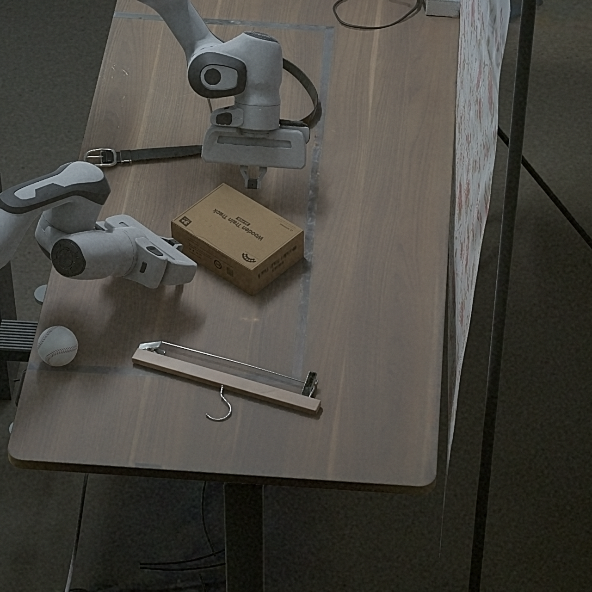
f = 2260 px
the wooden hanger @ (223,380) camera depth: 13 feet
the dark belt @ (134,156) camera depth: 15 feet
the brown cardboard package @ (272,248) camera depth: 14 feet
the white ball @ (61,344) camera depth: 13 feet
point (349,500) camera depth: 16 feet
point (325,410) camera depth: 13 feet
point (404,382) distance from viewpoint: 13 feet
point (284,58) minus point (225,392) depth: 2 feet
